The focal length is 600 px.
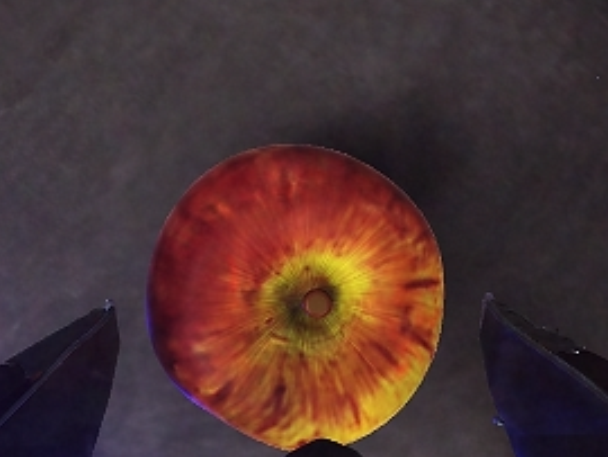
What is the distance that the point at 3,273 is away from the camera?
0.567ft

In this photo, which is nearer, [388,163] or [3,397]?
[3,397]

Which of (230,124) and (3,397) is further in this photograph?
(230,124)

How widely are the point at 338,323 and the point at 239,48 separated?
0.321 ft

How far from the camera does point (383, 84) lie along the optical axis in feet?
0.585

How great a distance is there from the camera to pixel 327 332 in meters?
0.118

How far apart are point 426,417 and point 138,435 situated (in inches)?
3.56

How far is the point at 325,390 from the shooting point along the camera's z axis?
0.112m

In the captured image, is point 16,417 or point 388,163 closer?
point 16,417

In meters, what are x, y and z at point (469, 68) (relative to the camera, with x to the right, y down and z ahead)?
(0.052, -0.051, 0.179)

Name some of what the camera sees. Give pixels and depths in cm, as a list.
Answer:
- red apple (296, 305): 12.3 cm

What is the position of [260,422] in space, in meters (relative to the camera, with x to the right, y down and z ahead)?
(-0.008, 0.038, 0.112)

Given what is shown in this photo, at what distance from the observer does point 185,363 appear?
0.368 feet

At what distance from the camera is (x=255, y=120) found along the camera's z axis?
0.177 m

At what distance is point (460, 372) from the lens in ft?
0.583

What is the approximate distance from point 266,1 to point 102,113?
6.2 centimetres

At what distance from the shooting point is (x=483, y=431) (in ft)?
0.583

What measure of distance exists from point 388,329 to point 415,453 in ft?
0.270
